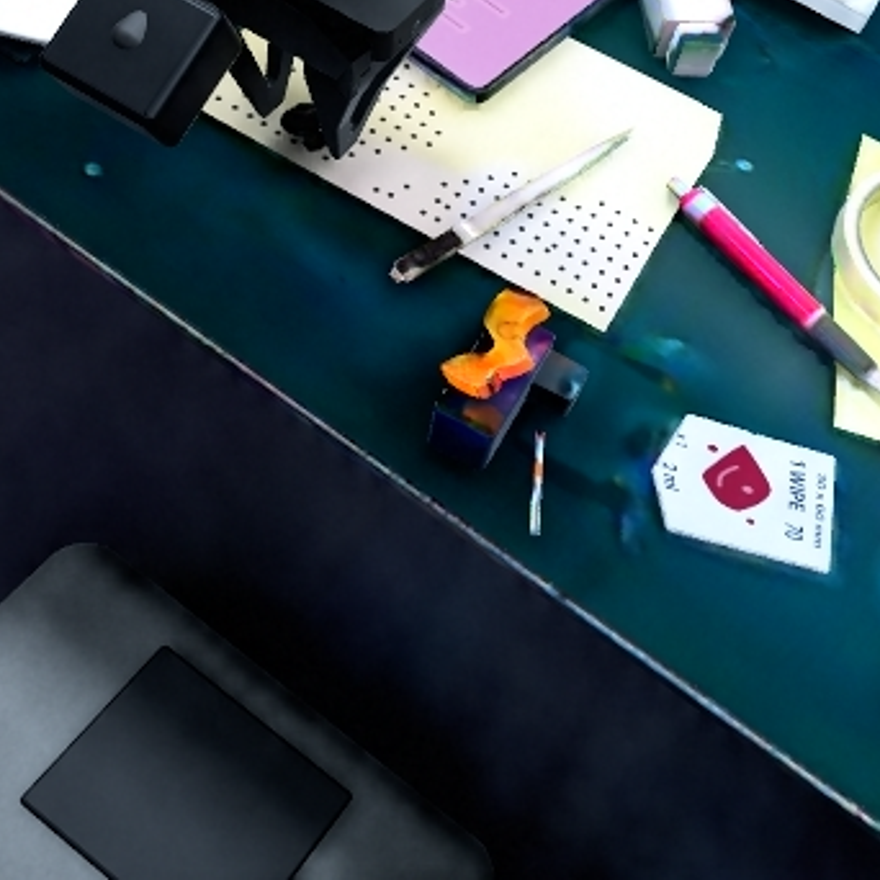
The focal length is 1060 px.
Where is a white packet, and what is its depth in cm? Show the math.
Location: (721, 477)
Endpoints: (653, 466), (830, 514)
Size in the image = sqrt((830 - 653)^2 + (514 - 466)^2) = 183 px
Actual size ≈ 7.2 cm
Depth = focal length * actual size / size in the image = 1060 * 7.2 / 183 = 41.7 cm
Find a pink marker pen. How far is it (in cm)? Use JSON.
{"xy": [780, 281], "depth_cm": 45.6}
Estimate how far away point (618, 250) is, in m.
0.462
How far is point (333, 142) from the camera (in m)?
0.429
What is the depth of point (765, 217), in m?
0.491
